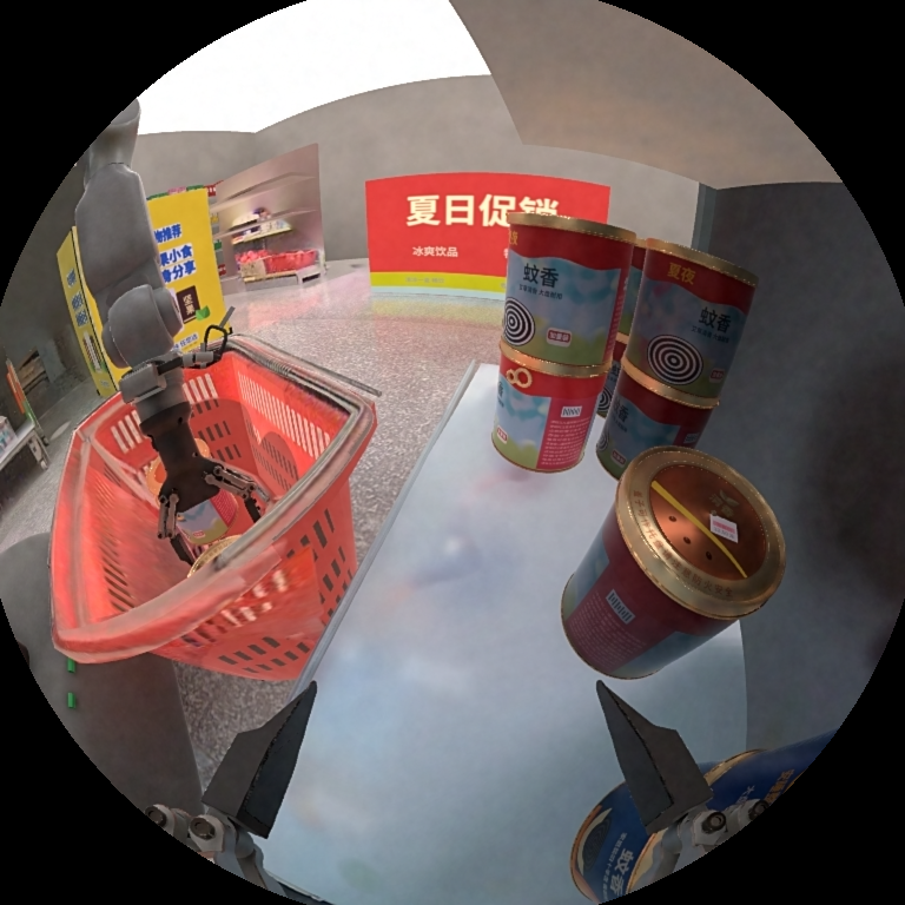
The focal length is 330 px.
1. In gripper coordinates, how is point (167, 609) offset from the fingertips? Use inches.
left: 6.6, down: 0.7 and forward: 1.1
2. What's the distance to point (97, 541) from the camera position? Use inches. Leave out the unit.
7.4
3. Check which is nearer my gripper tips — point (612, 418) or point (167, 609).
point (167, 609)
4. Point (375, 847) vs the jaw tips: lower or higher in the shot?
lower
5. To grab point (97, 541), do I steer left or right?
left
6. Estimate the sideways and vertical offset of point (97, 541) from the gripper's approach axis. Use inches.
left: 14.9 and down: 1.2
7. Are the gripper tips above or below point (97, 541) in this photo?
below
